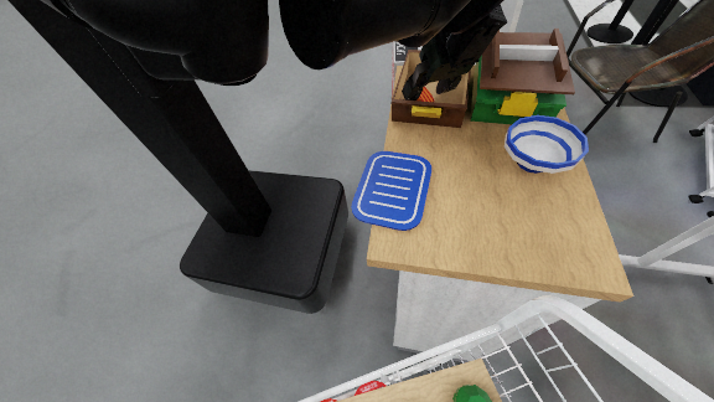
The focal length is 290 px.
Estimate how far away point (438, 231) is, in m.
0.473
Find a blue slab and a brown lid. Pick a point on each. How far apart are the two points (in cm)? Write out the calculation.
Blue slab: at (399, 207), depth: about 50.3 cm
Brown lid: at (520, 52), depth: about 55.7 cm
Offset in the image plane: about 38.8 cm
Depth offset = 55.7 - 50.3 = 5.4 cm
Total distance = sqrt(offset in the image plane^2 + depth offset^2) = sqrt(38.8^2 + 5.4^2) = 39.2 cm
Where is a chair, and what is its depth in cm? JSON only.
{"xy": [612, 71], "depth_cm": 143.5}
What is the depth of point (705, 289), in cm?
116.7
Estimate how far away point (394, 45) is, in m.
0.832
